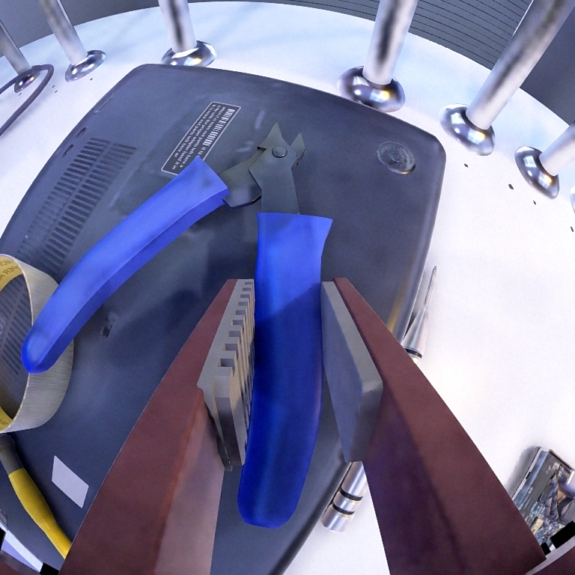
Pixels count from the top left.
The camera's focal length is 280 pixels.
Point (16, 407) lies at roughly 3.5 inches from the camera.
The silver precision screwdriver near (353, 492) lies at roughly 3.8 inches from the camera.
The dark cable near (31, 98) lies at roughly 6.5 inches from the camera.
